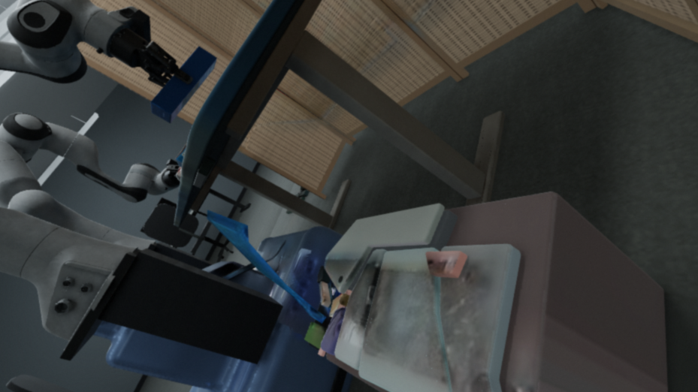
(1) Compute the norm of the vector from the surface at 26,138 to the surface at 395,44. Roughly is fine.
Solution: Approx. 1.42 meters
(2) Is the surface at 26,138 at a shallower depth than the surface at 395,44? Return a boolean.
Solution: True
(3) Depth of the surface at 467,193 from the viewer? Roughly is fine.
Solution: Approx. 0.90 meters
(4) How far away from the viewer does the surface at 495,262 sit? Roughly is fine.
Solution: Approx. 0.37 meters
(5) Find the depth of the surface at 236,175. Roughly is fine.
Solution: Approx. 1.52 meters
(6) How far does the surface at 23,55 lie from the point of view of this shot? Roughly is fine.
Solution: Approx. 0.68 meters
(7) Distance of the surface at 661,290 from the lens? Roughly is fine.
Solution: Approx. 0.49 meters
